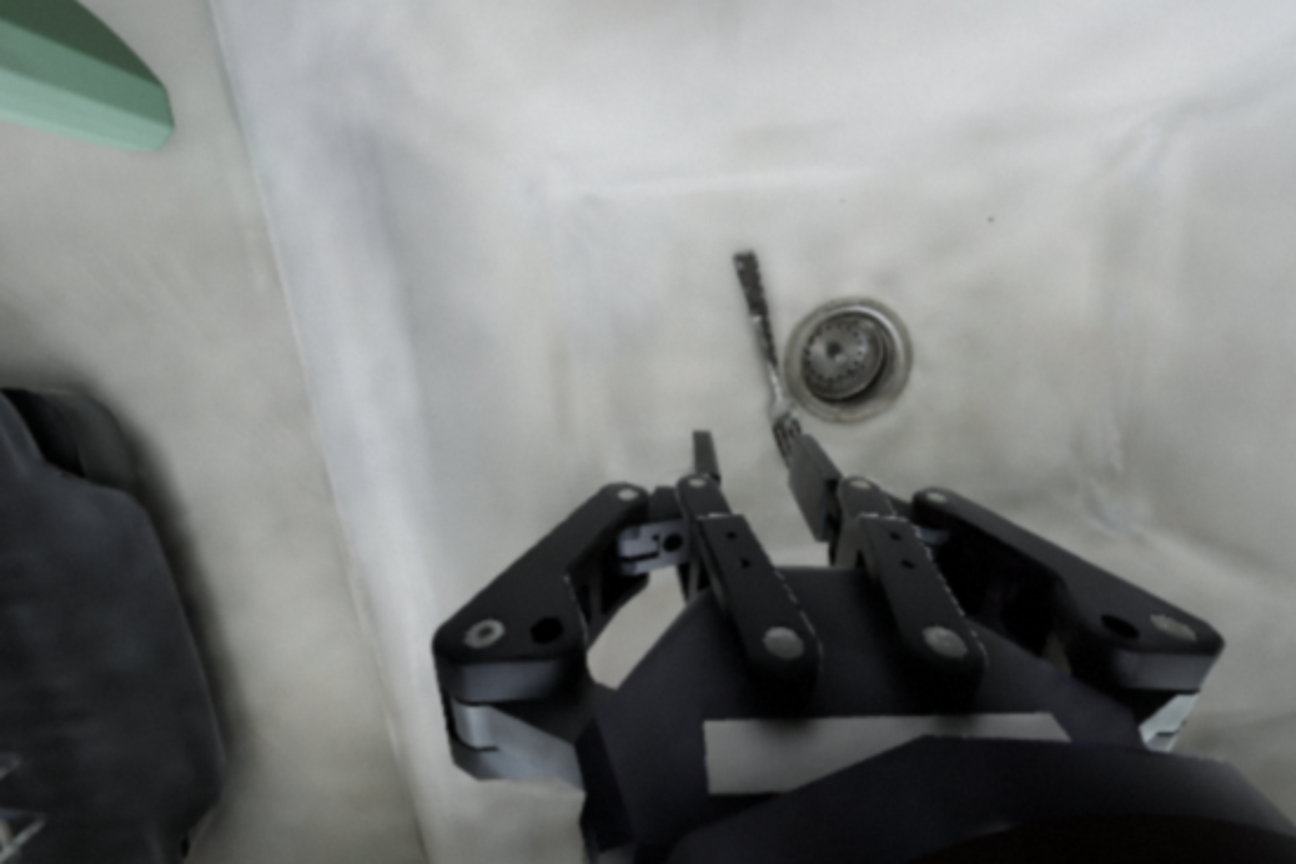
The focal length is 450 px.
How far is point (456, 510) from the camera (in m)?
0.235
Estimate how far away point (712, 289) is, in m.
0.384
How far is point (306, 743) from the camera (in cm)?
24.9
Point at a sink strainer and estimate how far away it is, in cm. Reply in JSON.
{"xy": [839, 358], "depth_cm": 42.3}
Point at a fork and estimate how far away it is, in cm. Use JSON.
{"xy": [778, 412], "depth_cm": 40.7}
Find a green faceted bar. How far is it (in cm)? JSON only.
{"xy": [90, 85], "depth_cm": 15.9}
